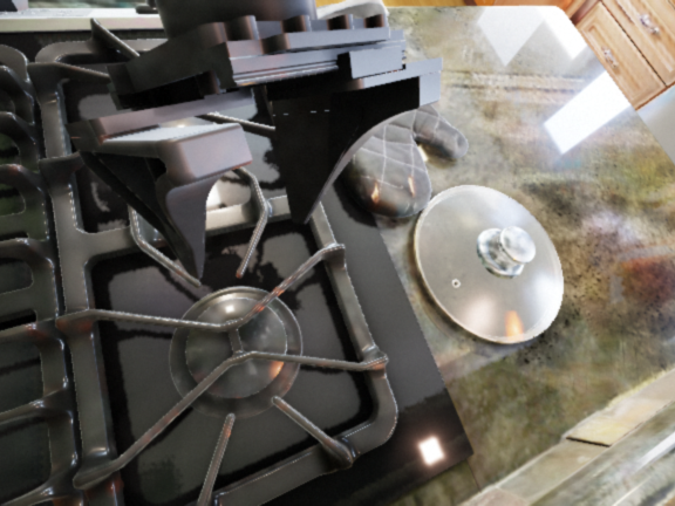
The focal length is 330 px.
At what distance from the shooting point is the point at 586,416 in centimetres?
35.9

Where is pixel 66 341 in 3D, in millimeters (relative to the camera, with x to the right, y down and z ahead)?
(-201, 65, 241)

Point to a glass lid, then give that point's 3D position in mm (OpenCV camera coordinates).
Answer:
(527, 275), at (212, 25, 375)

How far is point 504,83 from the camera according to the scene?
526 mm

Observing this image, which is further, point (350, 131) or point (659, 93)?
point (659, 93)

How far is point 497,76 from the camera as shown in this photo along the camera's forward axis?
20.80 inches

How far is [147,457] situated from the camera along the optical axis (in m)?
0.25

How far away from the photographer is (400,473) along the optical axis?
0.29 m

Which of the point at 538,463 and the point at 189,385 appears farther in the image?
the point at 538,463

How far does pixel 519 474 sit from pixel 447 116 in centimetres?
42.8

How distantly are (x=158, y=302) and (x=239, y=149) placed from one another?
25.6 centimetres

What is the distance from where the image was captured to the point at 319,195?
20.0 cm

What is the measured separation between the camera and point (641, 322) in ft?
1.39

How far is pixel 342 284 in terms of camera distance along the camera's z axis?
1.016 ft

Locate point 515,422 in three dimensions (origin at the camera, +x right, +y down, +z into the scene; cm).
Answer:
(17.7, 17.0, 33.6)

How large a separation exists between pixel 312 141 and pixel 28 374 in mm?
279

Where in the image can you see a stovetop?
(89, 252)

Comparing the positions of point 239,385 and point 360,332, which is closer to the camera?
point 239,385

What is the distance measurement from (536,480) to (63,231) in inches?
17.86
